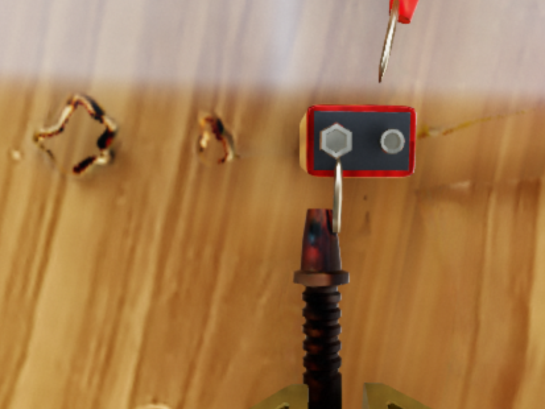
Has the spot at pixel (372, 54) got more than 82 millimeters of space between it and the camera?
yes

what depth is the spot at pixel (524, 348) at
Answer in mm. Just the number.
140

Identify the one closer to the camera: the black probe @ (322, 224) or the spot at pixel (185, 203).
black probe @ (322, 224)

